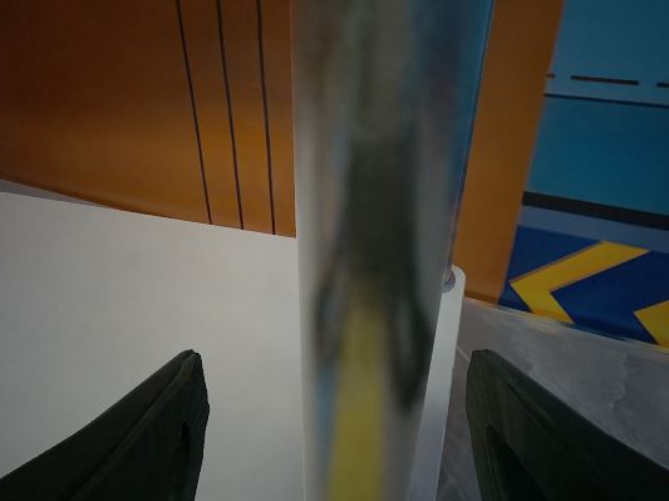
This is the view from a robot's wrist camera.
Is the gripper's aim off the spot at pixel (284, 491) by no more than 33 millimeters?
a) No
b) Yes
a
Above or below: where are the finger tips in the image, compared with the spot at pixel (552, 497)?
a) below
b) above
b
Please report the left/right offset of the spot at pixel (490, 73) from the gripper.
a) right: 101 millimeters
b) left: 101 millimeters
a
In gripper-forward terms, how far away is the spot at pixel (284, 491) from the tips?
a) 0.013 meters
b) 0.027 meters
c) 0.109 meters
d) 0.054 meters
b
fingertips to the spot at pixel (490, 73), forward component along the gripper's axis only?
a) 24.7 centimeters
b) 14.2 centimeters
a
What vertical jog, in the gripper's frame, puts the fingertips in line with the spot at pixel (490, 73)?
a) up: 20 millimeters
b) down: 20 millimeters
a
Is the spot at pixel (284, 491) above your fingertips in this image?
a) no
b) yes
a
